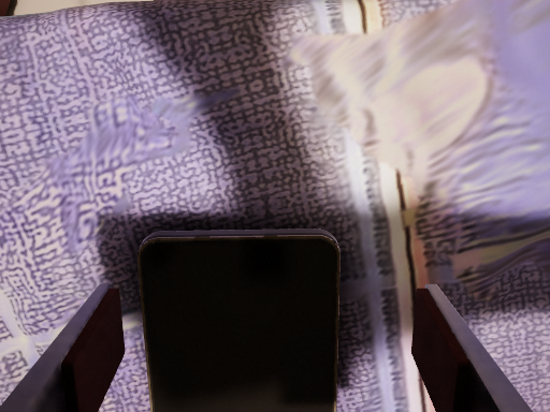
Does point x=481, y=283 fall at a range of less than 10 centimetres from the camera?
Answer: No
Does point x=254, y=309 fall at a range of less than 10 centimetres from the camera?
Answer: No
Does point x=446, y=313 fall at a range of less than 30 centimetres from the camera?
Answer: Yes
